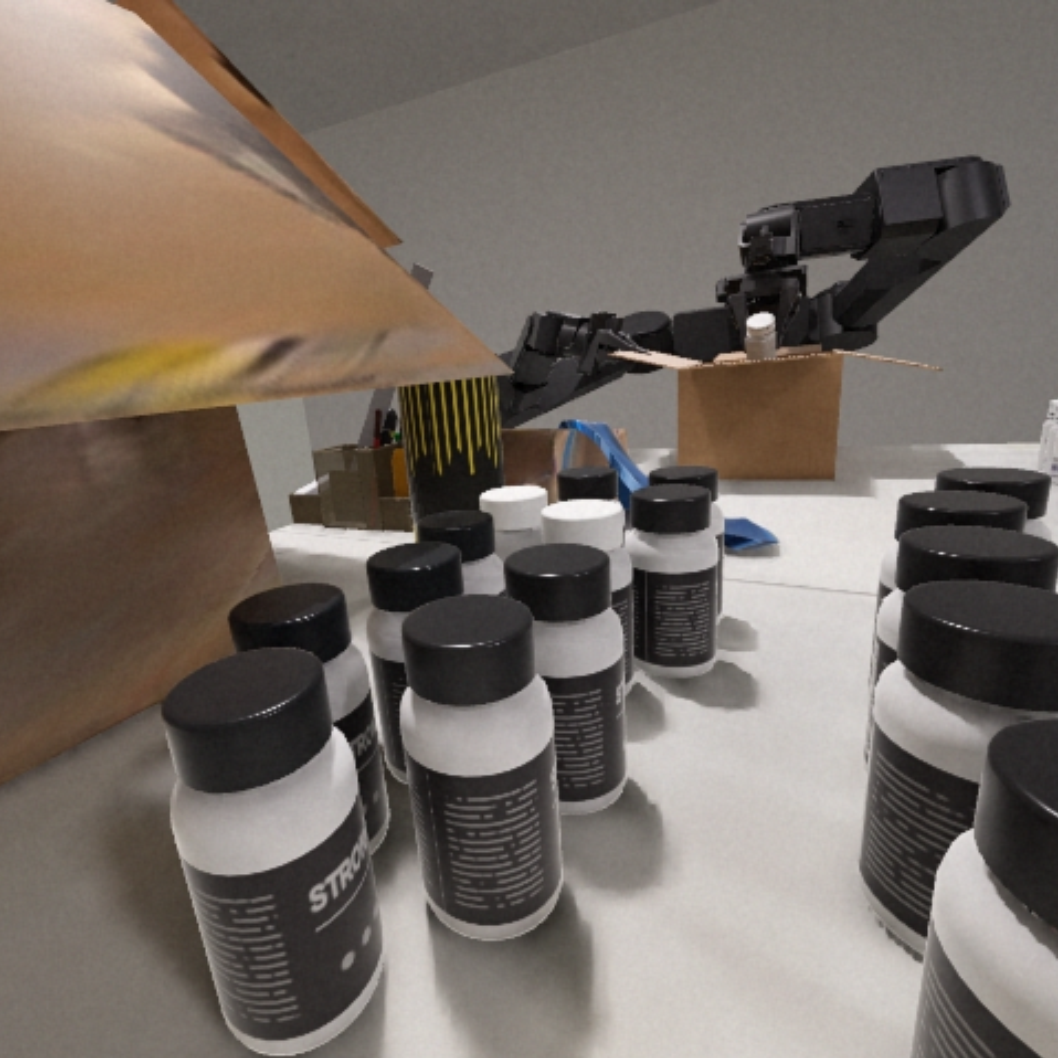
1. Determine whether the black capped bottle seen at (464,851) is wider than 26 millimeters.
yes
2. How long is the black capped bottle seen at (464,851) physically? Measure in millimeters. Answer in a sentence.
The span of the black capped bottle seen at (464,851) along its longest direction is 107 millimeters.
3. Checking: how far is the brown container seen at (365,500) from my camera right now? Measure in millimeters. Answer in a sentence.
The brown container seen at (365,500) has a depth from the camera of 692 millimeters.
